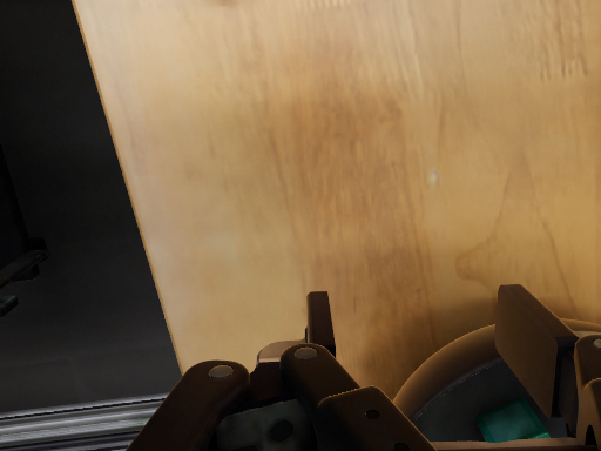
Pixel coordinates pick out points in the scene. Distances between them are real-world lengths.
how far away is point (522, 340) from point (505, 200)
Answer in a sentence. I'd say 13.1cm.
i need the depth for point (522, 340)
Tell me briefly. Estimated at 14.4cm.
How much farther away does point (90, 120) sit than point (505, 200)? Tell me briefly. 70.5cm more distance.
quick check: point (69, 431) or point (551, 59) closer to cam? Answer in a sentence. Point (551, 59) is in front.
Range to point (328, 183)? Tell me briefly. Close to 25.7cm.
what's the real distance point (551, 59) to point (171, 123)
Answer in a sentence. It comes to 17.8cm.
Along the viewing direction, how far away is point (171, 123)? Answer in a sentence. That's 24.7cm.
